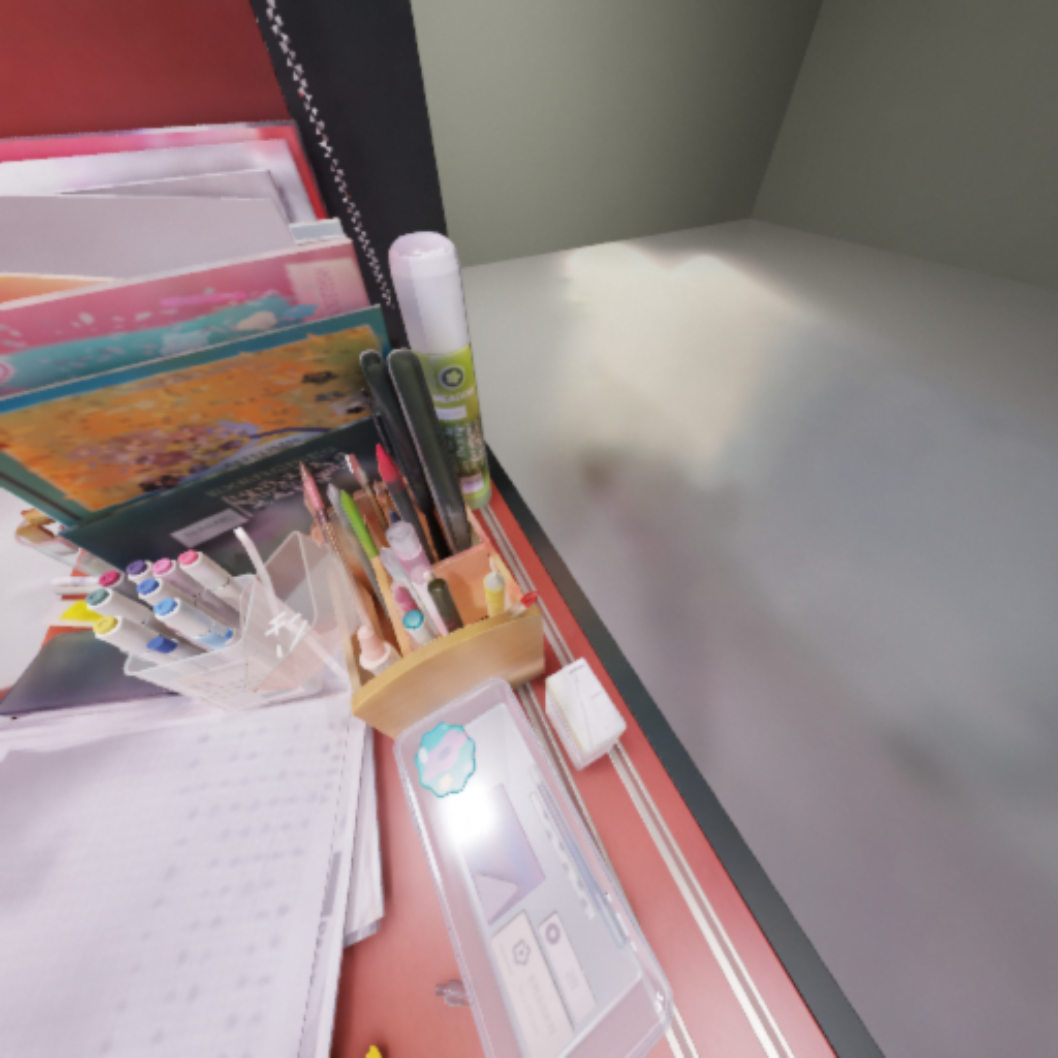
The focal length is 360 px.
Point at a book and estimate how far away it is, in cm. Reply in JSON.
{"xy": [116, 434], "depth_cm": 18.6}
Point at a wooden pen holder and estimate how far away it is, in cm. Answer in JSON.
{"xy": [465, 602], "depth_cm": 31.6}
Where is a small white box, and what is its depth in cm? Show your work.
Location: (589, 726)
Edge pixels: (554, 674), (605, 752)
Size in pixels = sqrt((605 - 554)**2 + (752 - 674)**2) = 93 px
Actual size ~ 6.0 cm
Depth = focal length * actual size / size in pixels = 360 * 6.0 / 93 = 23.2 cm
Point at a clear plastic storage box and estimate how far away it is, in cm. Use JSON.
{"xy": [486, 790], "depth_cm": 22.4}
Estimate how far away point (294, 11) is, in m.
0.25
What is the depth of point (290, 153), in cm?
25.4
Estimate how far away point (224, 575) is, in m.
0.24
